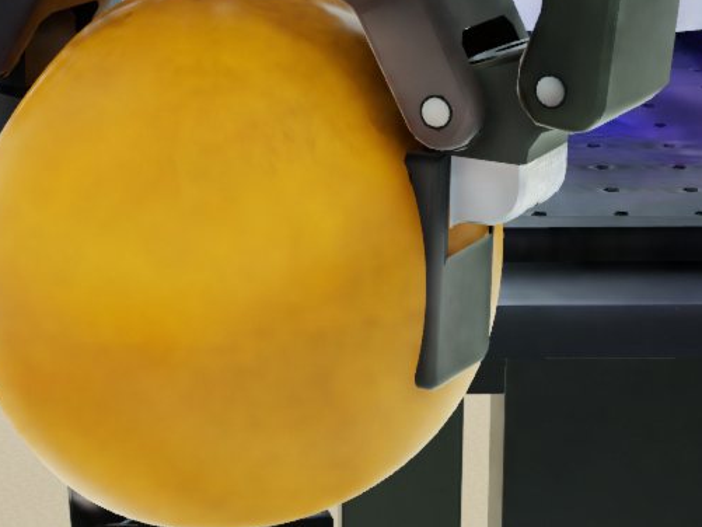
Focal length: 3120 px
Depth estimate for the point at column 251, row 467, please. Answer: Looks like 47.0 cm.
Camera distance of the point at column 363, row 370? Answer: That's 46.7 cm.
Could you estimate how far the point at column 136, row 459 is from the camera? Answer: Its depth is about 47.0 cm.
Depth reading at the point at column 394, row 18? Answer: Roughly 46.0 cm.
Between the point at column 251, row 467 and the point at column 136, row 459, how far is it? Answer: They're about 1.7 cm apart.
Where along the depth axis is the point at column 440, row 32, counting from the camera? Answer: 45.8 cm or so.
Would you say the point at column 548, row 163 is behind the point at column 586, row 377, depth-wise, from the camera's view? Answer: No.
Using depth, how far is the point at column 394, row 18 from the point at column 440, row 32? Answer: It's about 0.7 cm.
